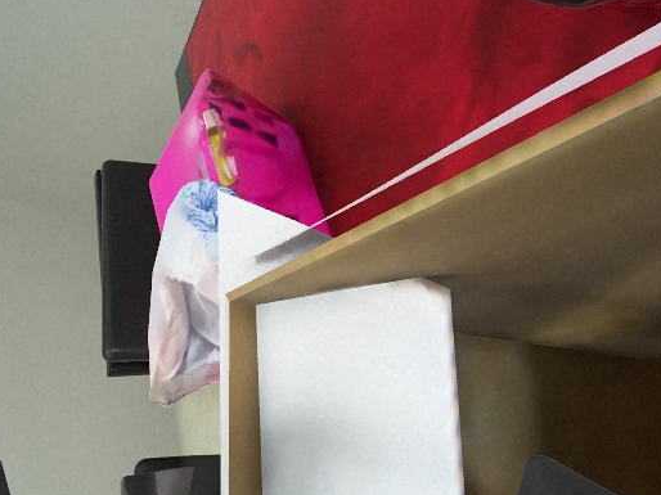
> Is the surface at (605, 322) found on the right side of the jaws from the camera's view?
Yep.
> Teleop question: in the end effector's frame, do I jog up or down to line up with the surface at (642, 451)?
down
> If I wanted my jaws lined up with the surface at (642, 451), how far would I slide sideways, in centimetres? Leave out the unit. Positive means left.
-14.4
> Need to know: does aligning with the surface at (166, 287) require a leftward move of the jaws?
Yep.
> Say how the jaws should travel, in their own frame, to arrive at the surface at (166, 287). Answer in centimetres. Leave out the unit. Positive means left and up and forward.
[7.9, -12.4, 34.6]
